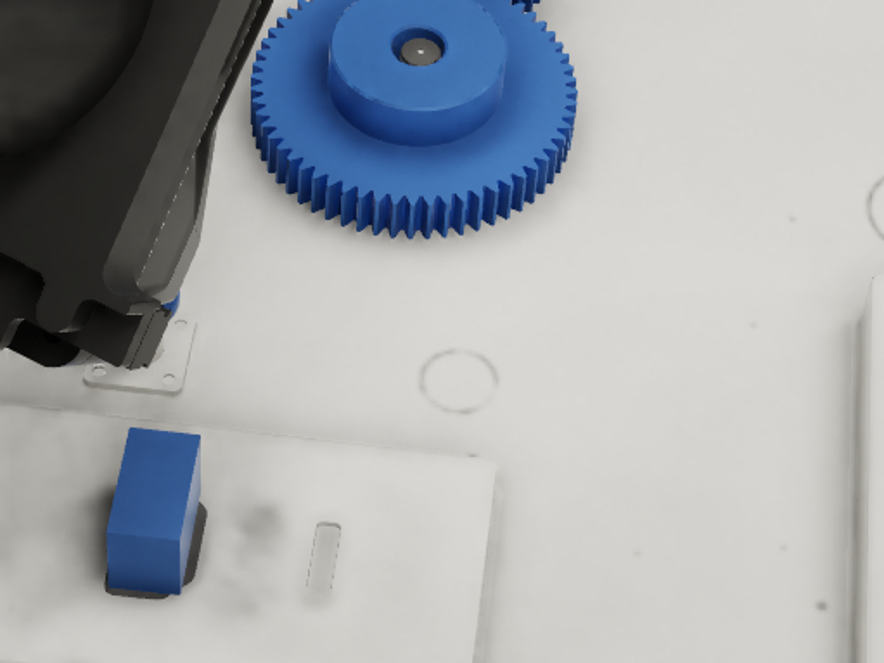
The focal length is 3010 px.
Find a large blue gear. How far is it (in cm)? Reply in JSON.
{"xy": [419, 151], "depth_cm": 56.7}
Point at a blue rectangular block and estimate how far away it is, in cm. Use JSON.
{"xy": [168, 518], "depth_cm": 48.6}
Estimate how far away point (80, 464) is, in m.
0.511
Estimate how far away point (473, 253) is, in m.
0.564
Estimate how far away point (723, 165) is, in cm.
58.6
